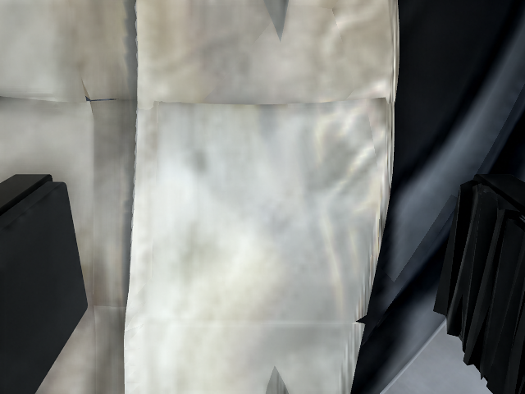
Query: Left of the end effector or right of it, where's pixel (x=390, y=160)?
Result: right
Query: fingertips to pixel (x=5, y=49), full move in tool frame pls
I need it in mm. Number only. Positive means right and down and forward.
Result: -63, -33, 39
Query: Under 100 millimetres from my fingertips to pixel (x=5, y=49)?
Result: Yes
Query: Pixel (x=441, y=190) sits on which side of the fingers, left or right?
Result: right
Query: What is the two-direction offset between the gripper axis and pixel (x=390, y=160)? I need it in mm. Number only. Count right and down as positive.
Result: 28, -11
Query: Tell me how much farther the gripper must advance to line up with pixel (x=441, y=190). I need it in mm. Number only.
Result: 38
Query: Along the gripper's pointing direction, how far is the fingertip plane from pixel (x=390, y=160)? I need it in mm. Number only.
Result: 19
